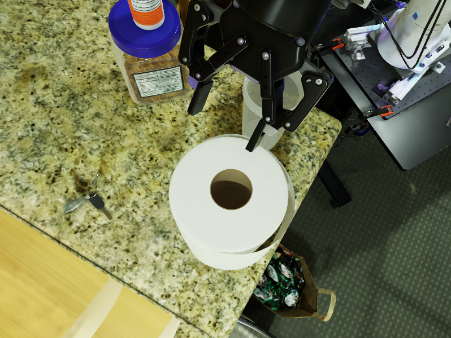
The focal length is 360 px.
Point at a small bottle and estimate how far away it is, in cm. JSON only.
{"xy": [142, 16], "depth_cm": 54.2}
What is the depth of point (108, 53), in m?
0.748
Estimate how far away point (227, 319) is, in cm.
61.7
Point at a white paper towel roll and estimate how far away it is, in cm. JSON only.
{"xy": [234, 215], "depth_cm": 38.8}
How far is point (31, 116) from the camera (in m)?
0.687
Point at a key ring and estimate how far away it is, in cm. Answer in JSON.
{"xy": [96, 203], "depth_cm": 64.5}
